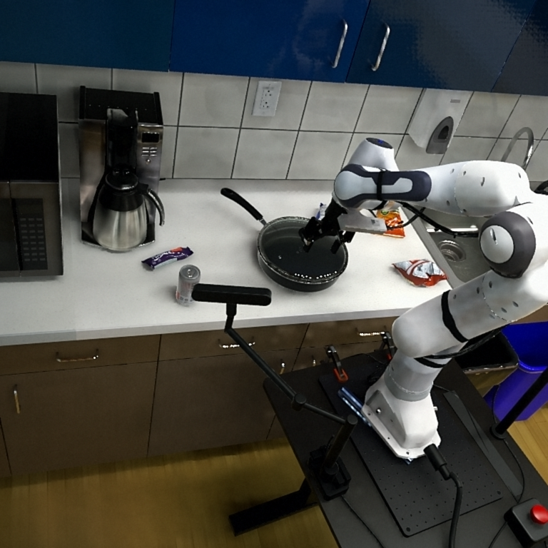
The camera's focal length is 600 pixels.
<question>Tell me which of the surface at (496, 140) and the cabinet door near (51, 430) sits nearer to the lens. Answer in a sentence.</question>
<answer>Looking at the surface at (496, 140) and the cabinet door near (51, 430), what sits nearer the lens is the cabinet door near (51, 430).</answer>
<question>What depth does the camera see the coffee maker near (113, 128) at in meters? Roughly is fine. Answer in a sentence.</question>
<answer>The range from the camera to the coffee maker near (113, 128) is 1.5m.</answer>
<question>What's the 3D distance the cabinet door near (51, 430) to the coffee maker near (113, 128) in meters? Roughly is fine. Answer in a sentence.</question>
<answer>The straight-line distance between the cabinet door near (51, 430) and the coffee maker near (113, 128) is 0.9m.</answer>
